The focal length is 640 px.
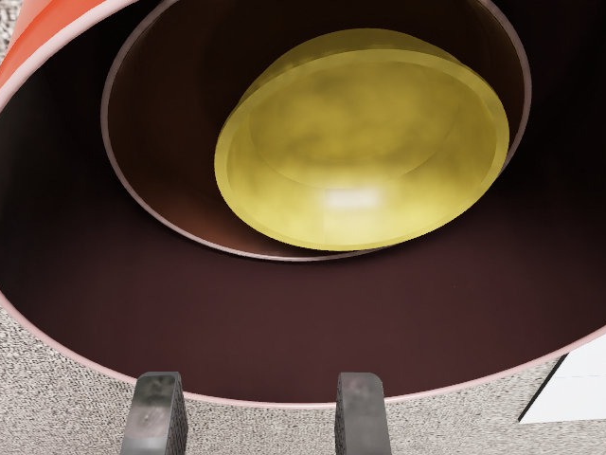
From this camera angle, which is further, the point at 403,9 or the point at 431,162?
the point at 431,162

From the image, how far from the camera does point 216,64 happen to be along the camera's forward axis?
23.3 centimetres

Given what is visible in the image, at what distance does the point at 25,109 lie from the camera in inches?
8.33

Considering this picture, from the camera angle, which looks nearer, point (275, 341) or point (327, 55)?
point (327, 55)

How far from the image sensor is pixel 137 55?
0.225m

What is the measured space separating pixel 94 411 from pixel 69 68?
1.153 feet

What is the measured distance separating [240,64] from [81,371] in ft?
0.976

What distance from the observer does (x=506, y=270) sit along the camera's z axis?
0.274 meters

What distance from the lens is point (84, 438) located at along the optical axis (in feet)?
1.819

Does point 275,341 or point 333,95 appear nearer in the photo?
point 333,95

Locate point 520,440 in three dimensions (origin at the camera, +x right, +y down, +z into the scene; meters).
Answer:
(0.209, 0.204, 0.624)

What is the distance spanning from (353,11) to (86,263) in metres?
0.134

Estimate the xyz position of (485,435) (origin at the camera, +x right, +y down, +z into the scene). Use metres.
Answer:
(0.170, 0.194, 0.607)

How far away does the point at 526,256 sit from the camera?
0.269m

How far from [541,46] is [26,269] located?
0.198 metres

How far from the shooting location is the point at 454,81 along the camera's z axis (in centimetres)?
23.3

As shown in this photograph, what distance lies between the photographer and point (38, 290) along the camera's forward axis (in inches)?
8.32
